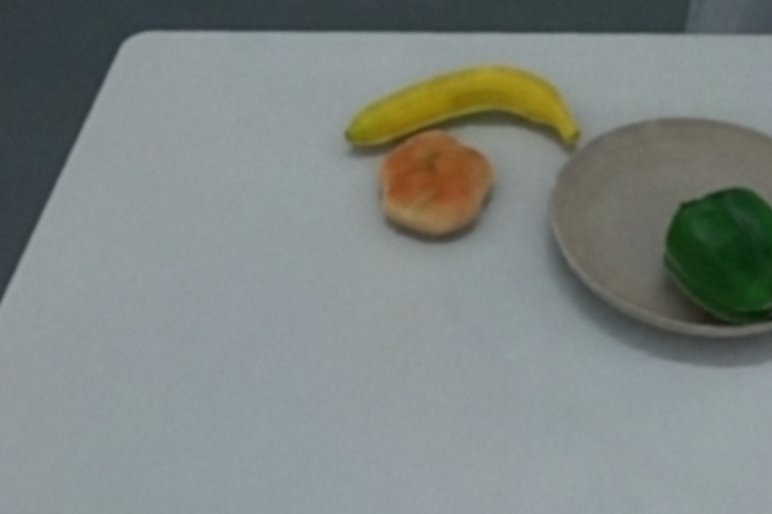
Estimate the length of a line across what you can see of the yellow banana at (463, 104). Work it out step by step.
True size ~ 16.2 cm
Endpoints: (368, 105), (564, 103)
Apparent size = sqrt((564 - 368)**2 + (105 - 103)**2) = 196 px
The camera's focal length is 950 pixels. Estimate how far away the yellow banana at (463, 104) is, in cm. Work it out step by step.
Distance from the camera = focal length * true size / apparent size = 950 * 16.2 / 196 = 78.5 cm
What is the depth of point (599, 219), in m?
0.727
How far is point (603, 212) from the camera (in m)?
0.732
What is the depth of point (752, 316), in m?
0.634
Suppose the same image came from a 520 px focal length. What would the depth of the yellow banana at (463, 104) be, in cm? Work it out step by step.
Distance from the camera = focal length * true size / apparent size = 520 * 16.2 / 196 = 43.0 cm
